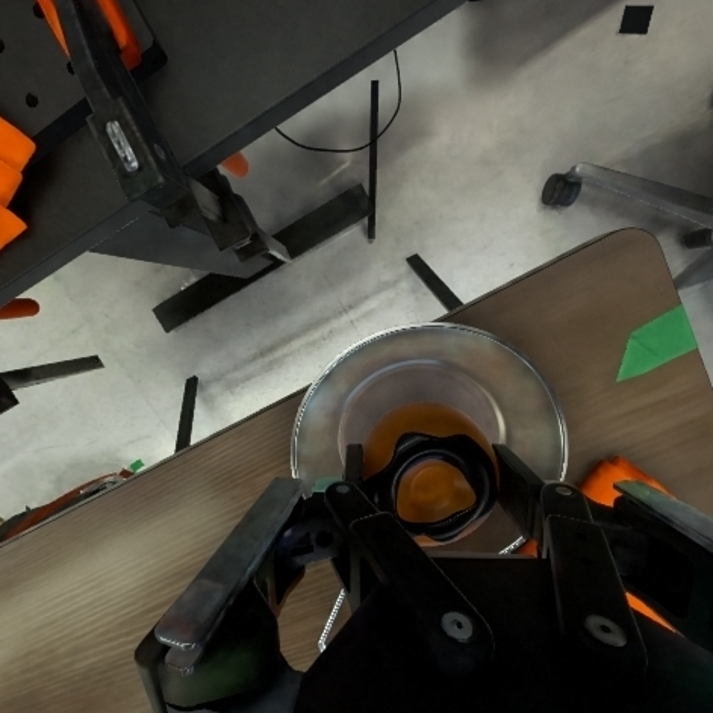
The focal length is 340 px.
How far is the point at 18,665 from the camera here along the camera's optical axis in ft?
0.736

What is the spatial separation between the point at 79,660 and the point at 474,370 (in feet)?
1.098

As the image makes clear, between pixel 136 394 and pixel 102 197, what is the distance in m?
0.919

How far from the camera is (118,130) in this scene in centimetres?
12.3

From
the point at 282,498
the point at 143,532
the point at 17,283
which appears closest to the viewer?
the point at 282,498

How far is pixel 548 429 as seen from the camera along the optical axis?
0.570 feet

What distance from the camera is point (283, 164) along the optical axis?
2.674 feet

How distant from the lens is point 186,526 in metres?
0.206

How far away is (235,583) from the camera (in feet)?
0.229

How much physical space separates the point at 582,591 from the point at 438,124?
3.034ft

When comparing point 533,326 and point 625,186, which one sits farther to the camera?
point 625,186

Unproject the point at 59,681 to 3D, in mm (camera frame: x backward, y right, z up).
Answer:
(-226, -216, -237)

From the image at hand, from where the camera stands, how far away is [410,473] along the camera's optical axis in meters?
0.141

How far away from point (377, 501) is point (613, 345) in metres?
0.149

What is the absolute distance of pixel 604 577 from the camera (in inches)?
2.90

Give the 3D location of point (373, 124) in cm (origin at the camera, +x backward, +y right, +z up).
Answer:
(-78.0, 3.0, 50.9)

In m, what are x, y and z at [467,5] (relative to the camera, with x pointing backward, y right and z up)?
(-0.759, 0.224, 0.731)

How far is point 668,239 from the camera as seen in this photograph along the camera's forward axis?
0.835 meters

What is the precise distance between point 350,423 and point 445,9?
20.5cm

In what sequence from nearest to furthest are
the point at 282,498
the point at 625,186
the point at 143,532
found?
the point at 282,498 < the point at 143,532 < the point at 625,186

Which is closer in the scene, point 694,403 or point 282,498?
point 282,498

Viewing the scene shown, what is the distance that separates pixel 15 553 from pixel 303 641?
200 millimetres
